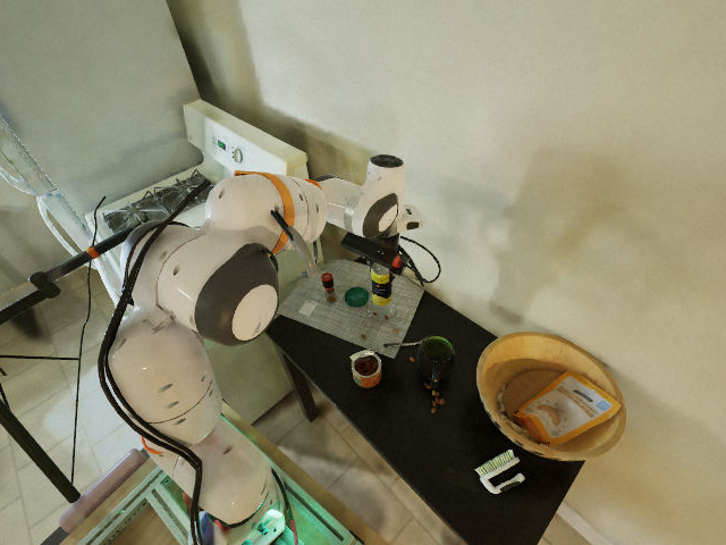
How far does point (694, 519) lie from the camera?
969 mm

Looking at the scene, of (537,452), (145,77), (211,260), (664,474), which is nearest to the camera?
(211,260)

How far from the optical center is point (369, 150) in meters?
1.12

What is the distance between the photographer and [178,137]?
5.081 feet

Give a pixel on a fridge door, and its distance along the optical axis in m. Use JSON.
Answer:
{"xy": [70, 227], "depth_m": 1.420}

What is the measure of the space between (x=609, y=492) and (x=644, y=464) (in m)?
0.24

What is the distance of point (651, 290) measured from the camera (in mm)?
733

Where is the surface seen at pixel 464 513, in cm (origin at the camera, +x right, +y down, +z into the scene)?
(22.5, 54.4, 82.5)

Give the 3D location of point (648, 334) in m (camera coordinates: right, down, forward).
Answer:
(0.591, 0.129, 0.788)

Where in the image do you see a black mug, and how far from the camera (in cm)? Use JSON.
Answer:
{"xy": [433, 348], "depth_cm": 107.9}

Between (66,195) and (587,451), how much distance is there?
187.1 centimetres

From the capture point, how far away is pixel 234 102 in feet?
5.33

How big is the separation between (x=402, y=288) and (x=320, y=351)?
0.37 meters

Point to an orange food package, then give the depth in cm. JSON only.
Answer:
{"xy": [568, 402], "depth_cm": 87.4}

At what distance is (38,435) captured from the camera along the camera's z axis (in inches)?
66.73

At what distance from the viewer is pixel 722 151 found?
0.55 metres

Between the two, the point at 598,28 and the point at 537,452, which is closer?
the point at 598,28

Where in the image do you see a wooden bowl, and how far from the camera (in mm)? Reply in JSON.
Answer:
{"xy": [508, 363], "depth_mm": 996}

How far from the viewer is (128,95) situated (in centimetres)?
134.1

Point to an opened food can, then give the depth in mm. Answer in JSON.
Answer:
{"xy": [365, 379], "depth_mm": 1000}

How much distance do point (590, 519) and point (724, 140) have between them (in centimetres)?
134.1

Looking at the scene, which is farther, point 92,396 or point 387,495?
point 92,396
